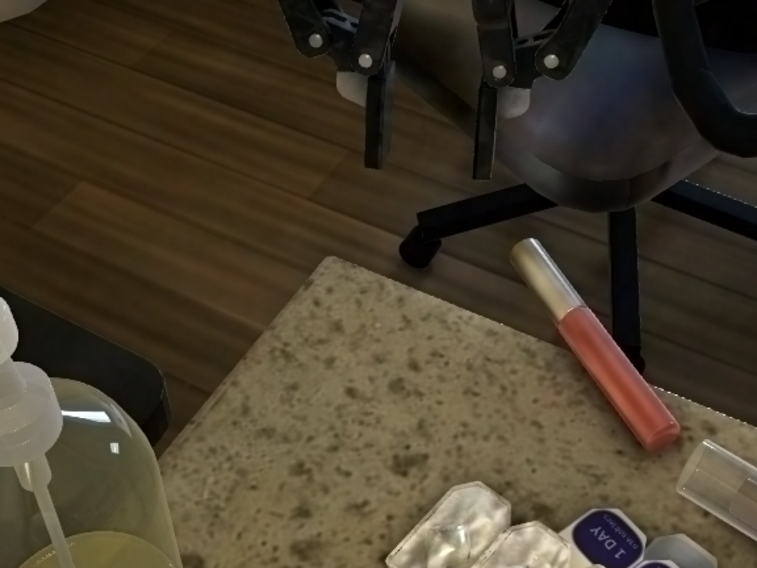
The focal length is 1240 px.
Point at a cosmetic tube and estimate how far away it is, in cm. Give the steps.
Position in the image: (586, 330)
Edges: (569, 312), (668, 445)
Apparent size = √((668 - 569)² + (445 - 312)²) = 166 px
Physical size ≈ 7.4 cm
Depth = focal length × physical size / apparent size = 1240 × 7.4 / 166 = 55.3 cm
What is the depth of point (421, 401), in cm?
54.6
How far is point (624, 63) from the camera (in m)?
1.413
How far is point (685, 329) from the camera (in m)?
1.682
